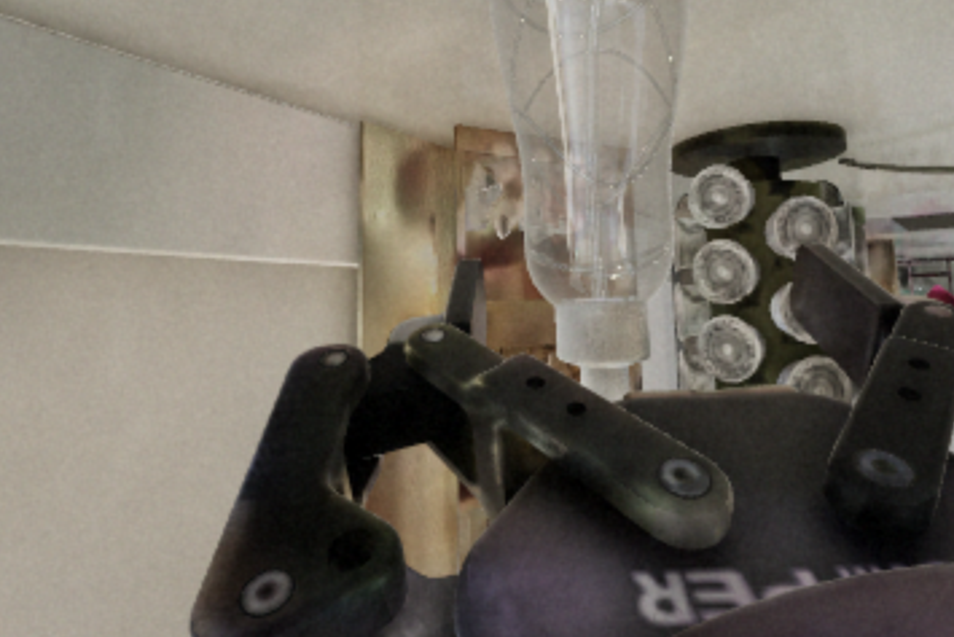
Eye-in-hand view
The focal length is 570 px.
Q: To get my fingers lined up with the spot at (x=81, y=84), which way and how far do I move sideways?
A: 24.5cm to the left, more or less.
Q: Estimate how much forward motion is left before the fingertips draw level with the spot at (x=81, y=84).
A: About 13.5cm, forward only.
Q: From the hand camera, give the spot at (x=81, y=84)'s vertical offset from the gripper centerline.
A: Just 3.5cm up.
